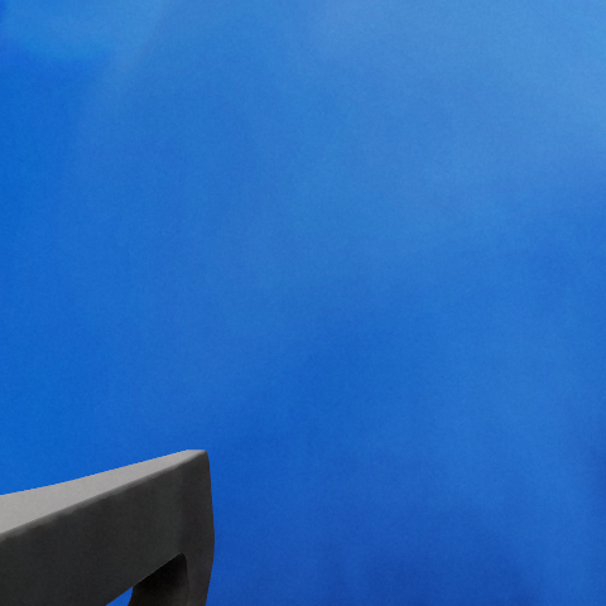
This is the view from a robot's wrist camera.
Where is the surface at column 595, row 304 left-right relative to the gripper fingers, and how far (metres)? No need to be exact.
Right: 0.04 metres
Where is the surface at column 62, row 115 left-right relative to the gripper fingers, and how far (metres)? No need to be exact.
Left: 0.09 metres
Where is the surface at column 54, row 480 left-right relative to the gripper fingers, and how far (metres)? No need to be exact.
Left: 0.08 metres
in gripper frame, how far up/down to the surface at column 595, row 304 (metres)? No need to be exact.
Down: 0.01 metres
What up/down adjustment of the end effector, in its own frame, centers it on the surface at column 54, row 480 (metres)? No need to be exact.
Down: 0.04 metres
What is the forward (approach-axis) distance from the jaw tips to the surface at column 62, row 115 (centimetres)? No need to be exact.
14 centimetres
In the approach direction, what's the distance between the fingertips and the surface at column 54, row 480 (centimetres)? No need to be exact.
8 centimetres
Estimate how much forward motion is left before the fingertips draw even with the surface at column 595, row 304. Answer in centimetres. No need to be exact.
10 centimetres
